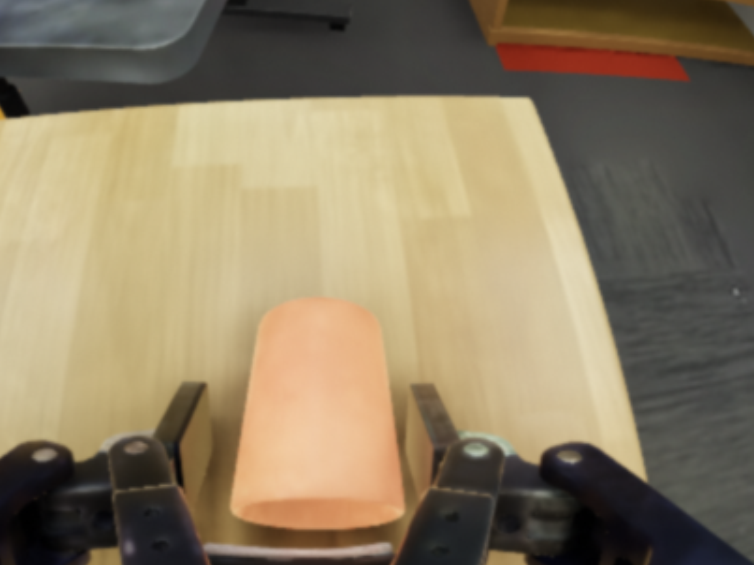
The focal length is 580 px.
Query: how wide would u say the orange plastic cup is
[mm] Format: JSON
Result: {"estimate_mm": 35}
Query: At what distance from the camera does the orange plastic cup appear in mm? Format: JSON
Result: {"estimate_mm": 122}
